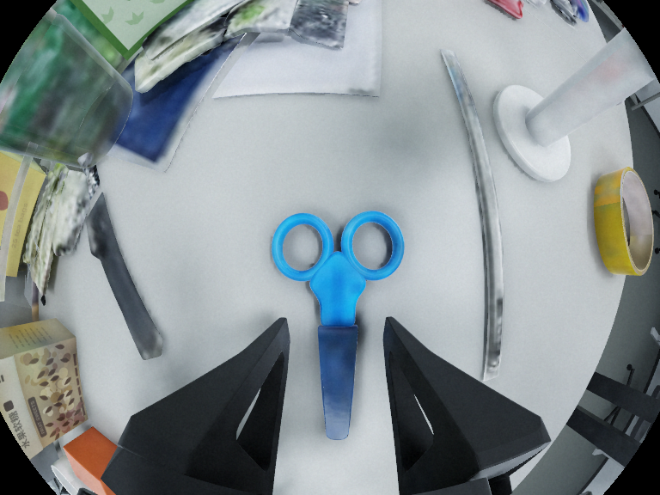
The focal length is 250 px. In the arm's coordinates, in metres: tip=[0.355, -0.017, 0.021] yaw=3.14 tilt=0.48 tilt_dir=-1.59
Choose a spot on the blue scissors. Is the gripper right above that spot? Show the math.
Blue scissors: pixel (345, 279)
Going straight down, the gripper lands at: (336, 321)
Gap right in the image ~ 0.005 m
Gap up in the image ~ 0.020 m
Image right, in the arm's axes = (cos(yaw), sin(yaw)) = (cos(3.14), sin(3.14)) = (-1.000, 0.002)
Image up, in the arm's axes = (-sin(yaw), cos(yaw)) = (-0.002, -1.000)
Move = gap right * image right + gap up * image up = 0.005 * (-1.000, 0.002) + 0.020 * (-0.002, -1.000) = (-0.005, -0.020) m
New position = tip + move = (0.355, -0.017) + (-0.005, -0.020) = (0.350, -0.037) m
Length of the move = sqrt((-0.005)**2 + (-0.020)**2) = 0.021 m
Lined up (within 0.02 m)? 0.021 >= 0.02, so no
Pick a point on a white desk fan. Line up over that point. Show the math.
White desk fan: pixel (540, 149)
Going straight down, the gripper lands at: (336, 321)
Gap right in the image ~ 0.135 m
Gap up in the image ~ 0.096 m
Image right, in the arm's axes = (cos(yaw), sin(yaw)) = (cos(3.14), sin(3.14)) = (-1.000, 0.002)
Image up, in the arm's axes = (-sin(yaw), cos(yaw)) = (-0.002, -1.000)
Move = gap right * image right + gap up * image up = 0.135 * (-1.000, 0.002) + 0.096 * (-0.002, -1.000) = (-0.135, -0.096) m
New position = tip + move = (0.355, -0.017) + (-0.135, -0.096) = (0.220, -0.113) m
Length of the move = sqrt((-0.135)**2 + (-0.096)**2) = 0.166 m
Lined up before moving (within 0.02 m)? 0.166 >= 0.02, so no
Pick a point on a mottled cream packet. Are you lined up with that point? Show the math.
Mottled cream packet: pixel (151, 70)
Going straight down, the gripper lands at: (336, 321)
Gap right in the image ~ -0.116 m
Gap up in the image ~ 0.152 m
Image right, in the arm's axes = (cos(yaw), sin(yaw)) = (cos(3.14), sin(3.14)) = (-1.000, 0.002)
Image up, in the arm's axes = (-sin(yaw), cos(yaw)) = (-0.002, -1.000)
Move = gap right * image right + gap up * image up = -0.116 * (-1.000, 0.002) + 0.152 * (-0.002, -1.000) = (0.116, -0.152) m
New position = tip + move = (0.355, -0.017) + (0.116, -0.152) = (0.471, -0.169) m
Length of the move = sqrt(0.116**2 + (-0.152)**2) = 0.191 m
Lined up (within 0.02 m)? 0.191 >= 0.02, so no
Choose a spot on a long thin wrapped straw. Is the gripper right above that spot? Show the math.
Long thin wrapped straw: pixel (475, 136)
Going straight down, the gripper lands at: (336, 321)
Gap right in the image ~ 0.082 m
Gap up in the image ~ 0.097 m
Image right, in the arm's axes = (cos(yaw), sin(yaw)) = (cos(3.14), sin(3.14)) = (-1.000, 0.002)
Image up, in the arm's axes = (-sin(yaw), cos(yaw)) = (-0.002, -1.000)
Move = gap right * image right + gap up * image up = 0.082 * (-1.000, 0.002) + 0.097 * (-0.002, -1.000) = (-0.082, -0.097) m
New position = tip + move = (0.355, -0.017) + (-0.082, -0.097) = (0.273, -0.114) m
Length of the move = sqrt((-0.082)**2 + (-0.097)**2) = 0.127 m
Lined up (within 0.02 m)? 0.127 >= 0.02, so no
